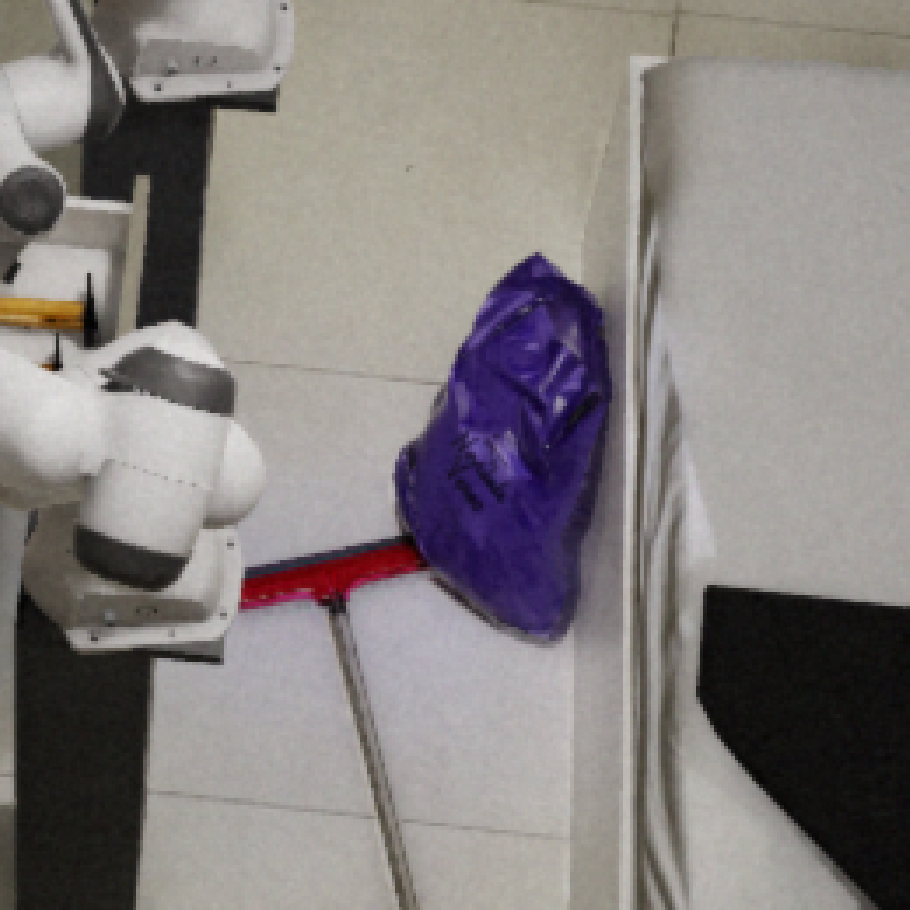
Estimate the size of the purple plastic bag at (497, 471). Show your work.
Real size ≈ 43.2 cm
Edge pixels: (474, 601), (537, 252)
Size in the image = √((537 − 474)² + (601 − 252)²) = 355 px
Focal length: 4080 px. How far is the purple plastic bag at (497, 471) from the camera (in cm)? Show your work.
Depth = focal length × real size / size in the image = 4080 × 43.2 / 355 = 496.5 cm
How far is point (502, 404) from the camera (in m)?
4.895
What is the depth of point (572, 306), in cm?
506.1
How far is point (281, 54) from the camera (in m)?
4.452
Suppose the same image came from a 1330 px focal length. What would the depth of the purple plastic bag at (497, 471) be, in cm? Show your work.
Depth = focal length × real size / size in the image = 1330 × 43.2 / 355 = 161.8 cm
